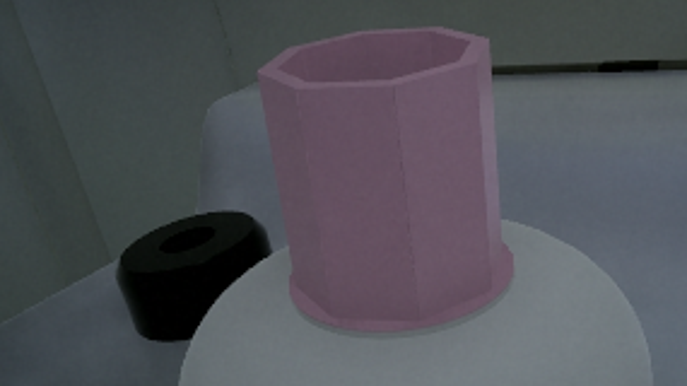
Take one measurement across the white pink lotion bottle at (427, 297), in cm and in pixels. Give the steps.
True span: about 3.6 cm
Endpoints: (219, 297), (626, 297)
Apparent span = 626 - 219 = 407 px
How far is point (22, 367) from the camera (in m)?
0.273
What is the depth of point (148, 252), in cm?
28.2
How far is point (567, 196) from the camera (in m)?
0.250
